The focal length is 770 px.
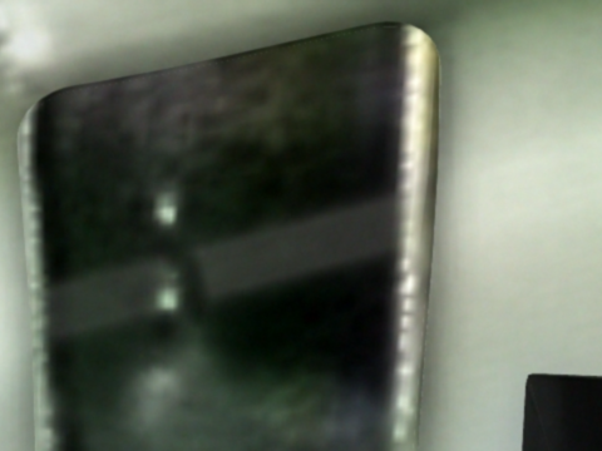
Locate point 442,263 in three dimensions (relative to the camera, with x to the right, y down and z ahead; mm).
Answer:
(30, 8, 162)

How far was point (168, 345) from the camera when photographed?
0.497 feet

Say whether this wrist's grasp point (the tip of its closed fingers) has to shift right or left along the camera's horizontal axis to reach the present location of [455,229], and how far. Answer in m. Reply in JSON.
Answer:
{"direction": "right", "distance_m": 0.045}

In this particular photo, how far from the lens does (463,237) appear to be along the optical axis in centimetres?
16.2

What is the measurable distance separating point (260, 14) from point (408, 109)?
3.9cm

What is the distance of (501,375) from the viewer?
0.162 meters

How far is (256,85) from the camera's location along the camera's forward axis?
151 mm

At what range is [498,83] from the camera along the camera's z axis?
0.162 meters

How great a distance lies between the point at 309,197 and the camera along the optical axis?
151 millimetres

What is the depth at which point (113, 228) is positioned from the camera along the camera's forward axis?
15.2cm

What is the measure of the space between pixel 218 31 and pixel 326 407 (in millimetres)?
81

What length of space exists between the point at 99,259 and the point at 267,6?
0.063 meters

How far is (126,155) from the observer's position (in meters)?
0.152

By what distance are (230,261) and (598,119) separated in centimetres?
8.3

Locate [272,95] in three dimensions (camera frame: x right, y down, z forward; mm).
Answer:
(-6, -25, 151)

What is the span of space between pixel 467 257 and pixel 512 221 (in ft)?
0.040

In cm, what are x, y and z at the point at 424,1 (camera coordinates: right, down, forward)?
(2.6, -4.7, 16.2)

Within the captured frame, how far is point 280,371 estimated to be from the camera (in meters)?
0.151

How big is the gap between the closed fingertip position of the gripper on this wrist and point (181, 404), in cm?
4.1

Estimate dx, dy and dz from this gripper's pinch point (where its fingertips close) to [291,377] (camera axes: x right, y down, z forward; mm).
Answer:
(10, 0, 38)

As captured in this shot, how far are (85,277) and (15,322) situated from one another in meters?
0.024
